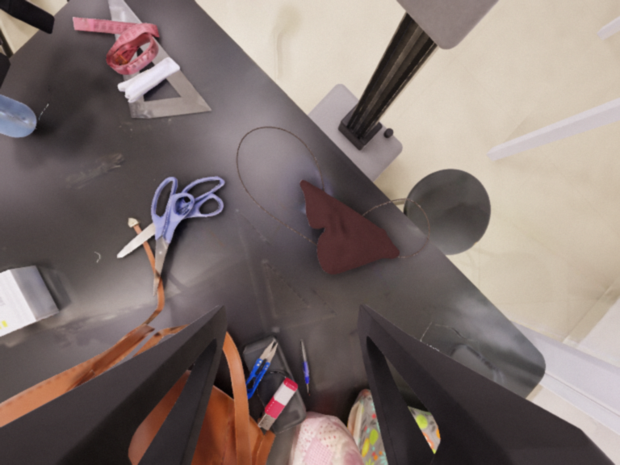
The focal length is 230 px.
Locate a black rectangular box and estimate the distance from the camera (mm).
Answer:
[252, 355], 351 mm

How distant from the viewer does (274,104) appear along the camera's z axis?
370 mm

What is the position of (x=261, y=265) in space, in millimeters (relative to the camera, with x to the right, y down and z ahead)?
(-80, 54, 376)

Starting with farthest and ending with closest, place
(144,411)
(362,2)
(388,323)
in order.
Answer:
(362,2)
(388,323)
(144,411)

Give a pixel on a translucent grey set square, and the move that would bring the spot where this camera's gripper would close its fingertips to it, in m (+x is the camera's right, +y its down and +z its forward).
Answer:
[191, 98], offset (-0.179, -0.252, 0.245)

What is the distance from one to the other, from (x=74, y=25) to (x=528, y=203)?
79.48 inches

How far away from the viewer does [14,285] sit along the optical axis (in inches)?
12.51

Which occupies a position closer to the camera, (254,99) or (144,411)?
(144,411)

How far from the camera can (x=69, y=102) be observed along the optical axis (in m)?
0.347

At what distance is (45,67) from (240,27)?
1.261 metres

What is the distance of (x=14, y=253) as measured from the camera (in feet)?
1.140

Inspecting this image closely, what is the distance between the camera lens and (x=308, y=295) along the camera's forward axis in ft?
1.259

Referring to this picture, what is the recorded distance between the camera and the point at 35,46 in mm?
341

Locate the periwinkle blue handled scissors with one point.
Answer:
(206, 196)

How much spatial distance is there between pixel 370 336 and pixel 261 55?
1.581m

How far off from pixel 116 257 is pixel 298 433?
0.404 meters

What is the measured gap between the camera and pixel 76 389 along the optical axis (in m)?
0.050

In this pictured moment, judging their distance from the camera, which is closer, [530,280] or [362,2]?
[362,2]

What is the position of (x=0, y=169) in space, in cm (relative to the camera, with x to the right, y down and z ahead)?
(-46.8, -9.5, 34.2)

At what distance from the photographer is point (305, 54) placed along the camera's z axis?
4.187 ft
